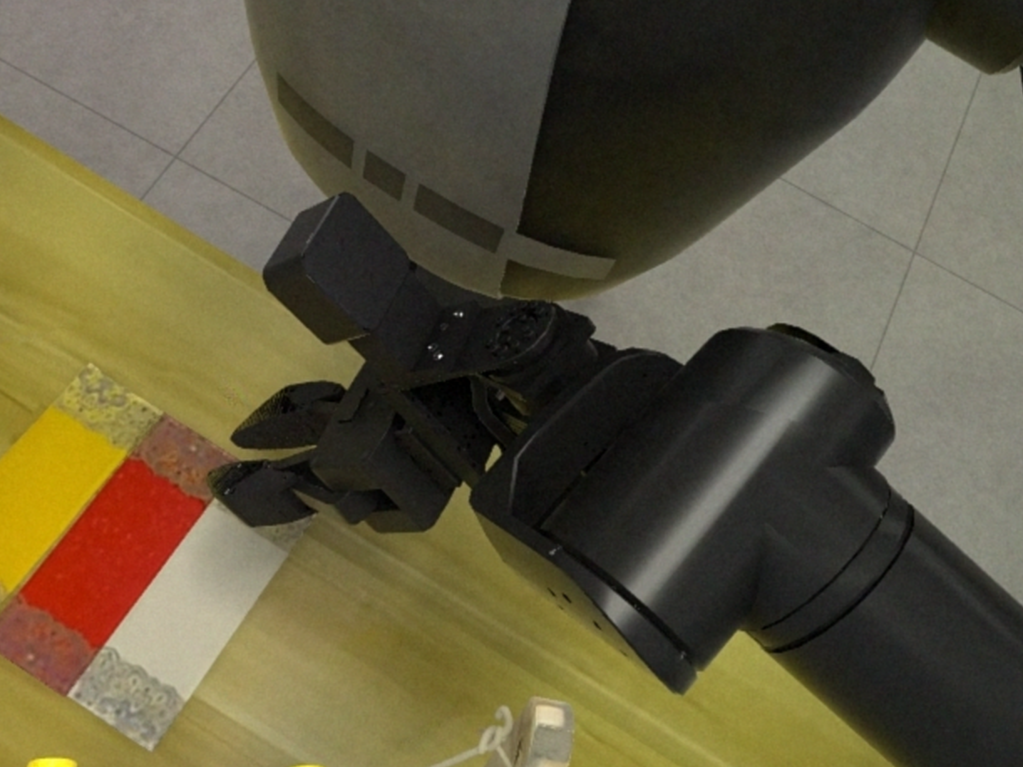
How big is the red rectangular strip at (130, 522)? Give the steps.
Physical size ≈ 20.6 cm
Edge pixels: (21, 668), (198, 433)
Size in pixels = √((198 - 21)² + (668 - 433)²) = 294 px
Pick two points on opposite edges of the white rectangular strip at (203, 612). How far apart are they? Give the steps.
Physical size ≈ 6.9 cm
Edge pixels: (154, 577), (234, 634)
Size in pixels = √((234 - 154)² + (634 - 577)²) = 98 px
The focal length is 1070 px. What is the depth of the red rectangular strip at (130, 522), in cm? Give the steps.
Depth = focal length · physical size / size in pixels = 1070 · 20.6 / 294 = 75.0 cm
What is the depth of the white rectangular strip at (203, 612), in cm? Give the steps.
Depth = focal length · physical size / size in pixels = 1070 · 6.9 / 98 = 75.3 cm
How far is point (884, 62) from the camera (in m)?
0.382
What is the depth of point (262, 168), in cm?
178.8
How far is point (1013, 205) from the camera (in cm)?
209.1
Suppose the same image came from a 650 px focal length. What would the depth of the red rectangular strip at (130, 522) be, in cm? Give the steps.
Depth = focal length · physical size / size in pixels = 650 · 20.6 / 294 = 45.5 cm
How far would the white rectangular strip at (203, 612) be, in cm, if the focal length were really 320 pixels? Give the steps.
Depth = focal length · physical size / size in pixels = 320 · 6.9 / 98 = 22.5 cm
